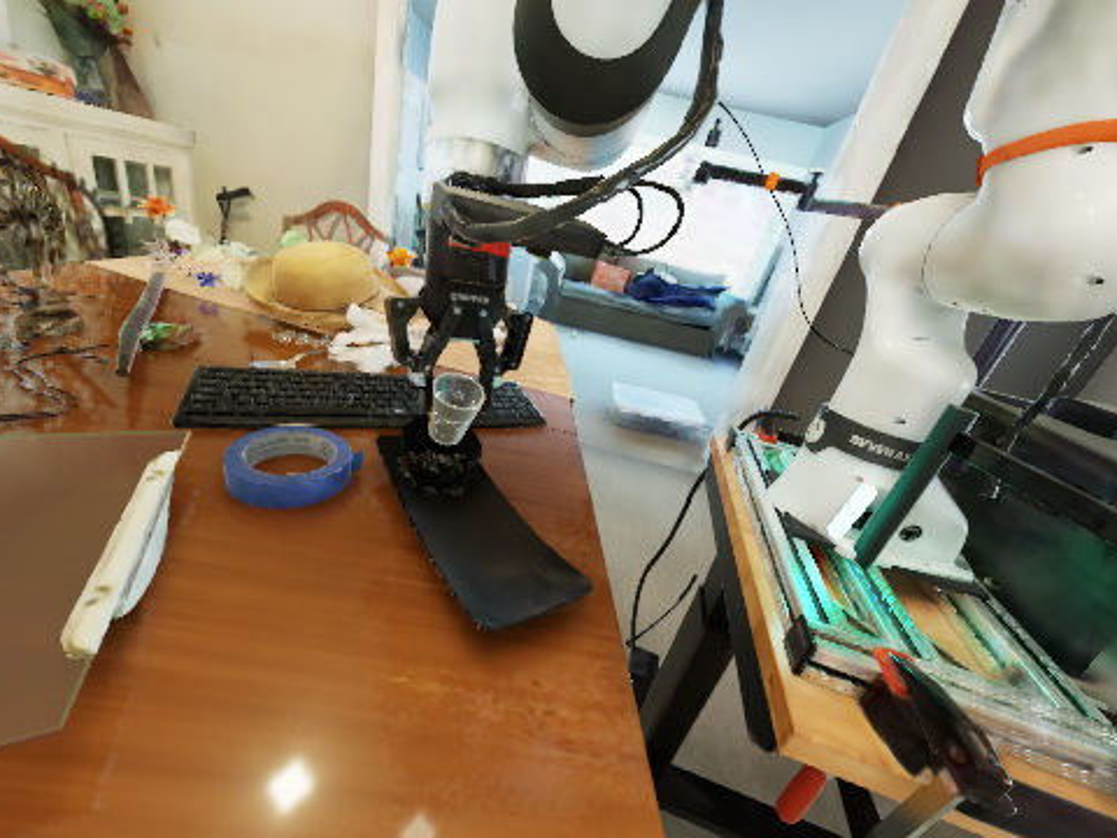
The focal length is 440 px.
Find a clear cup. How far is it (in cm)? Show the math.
Location: (452, 387)
Opposite edges: (452, 444), (460, 375)
Apparent size = √((460 − 452)² + (444 − 375)²) = 69 px
Actual size ≈ 7.0 cm
Depth = focal length × actual size ÷ apparent size = 440 × 7.0 ÷ 69 = 44.6 cm
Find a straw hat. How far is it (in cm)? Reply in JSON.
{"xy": [340, 266], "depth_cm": 80.8}
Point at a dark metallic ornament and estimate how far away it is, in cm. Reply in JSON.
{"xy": [40, 315], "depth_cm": 56.9}
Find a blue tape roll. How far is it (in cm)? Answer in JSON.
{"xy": [336, 471], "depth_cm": 40.5}
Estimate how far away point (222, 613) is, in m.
0.287
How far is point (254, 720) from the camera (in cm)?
23.7
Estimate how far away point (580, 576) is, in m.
0.344
